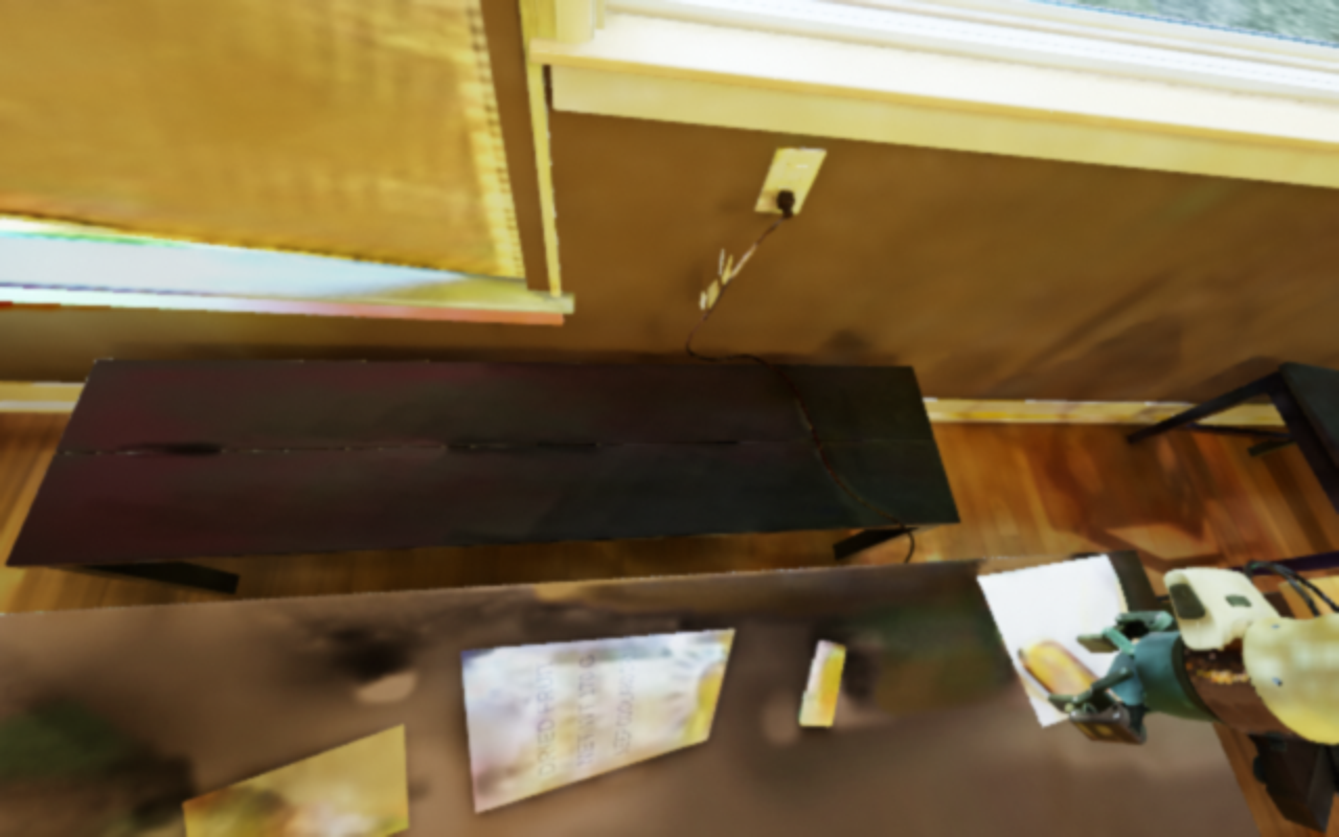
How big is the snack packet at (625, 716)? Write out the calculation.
Physical size ≈ 24.3 cm
Opposite edges: (468, 731), (715, 708)
Size in pixels = √((715 − 468)² + (731 − 708)²) = 248 px
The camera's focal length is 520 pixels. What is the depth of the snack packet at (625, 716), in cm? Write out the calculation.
Depth = focal length × physical size ÷ size in pixels = 520 × 24.3 ÷ 248 = 51.0 cm
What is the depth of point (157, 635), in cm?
50.4
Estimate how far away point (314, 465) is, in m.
0.871
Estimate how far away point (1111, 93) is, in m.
0.711
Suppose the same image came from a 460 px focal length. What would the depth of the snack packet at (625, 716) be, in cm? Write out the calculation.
Depth = focal length × physical size ÷ size in pixels = 460 × 24.3 ÷ 248 = 45.1 cm
